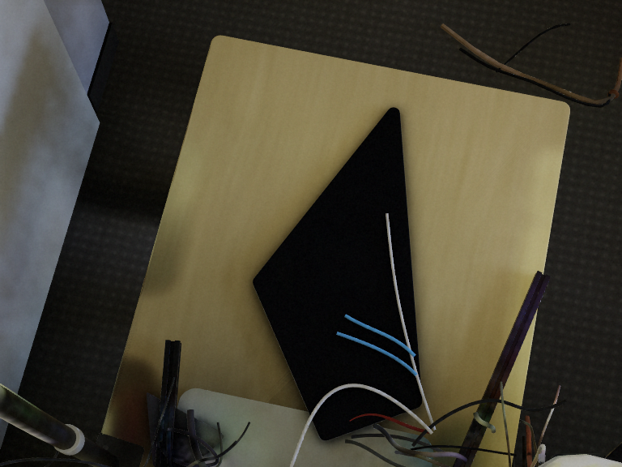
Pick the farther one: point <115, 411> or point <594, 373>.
Point <594, 373>
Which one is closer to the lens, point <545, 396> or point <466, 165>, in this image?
Point <466, 165>
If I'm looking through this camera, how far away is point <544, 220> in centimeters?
194 cm
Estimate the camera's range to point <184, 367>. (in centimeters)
186 cm
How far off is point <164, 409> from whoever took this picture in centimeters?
176 cm
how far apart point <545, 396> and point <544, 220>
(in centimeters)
78 cm
